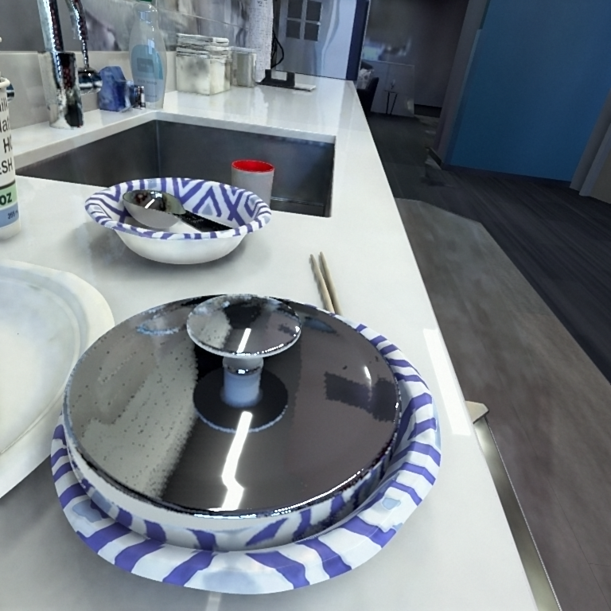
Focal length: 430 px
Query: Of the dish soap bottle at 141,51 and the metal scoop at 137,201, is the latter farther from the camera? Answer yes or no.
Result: no
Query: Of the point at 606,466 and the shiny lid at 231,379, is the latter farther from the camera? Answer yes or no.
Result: no
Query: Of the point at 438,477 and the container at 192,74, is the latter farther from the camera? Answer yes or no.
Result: yes
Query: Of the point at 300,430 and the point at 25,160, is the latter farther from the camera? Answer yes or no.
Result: yes
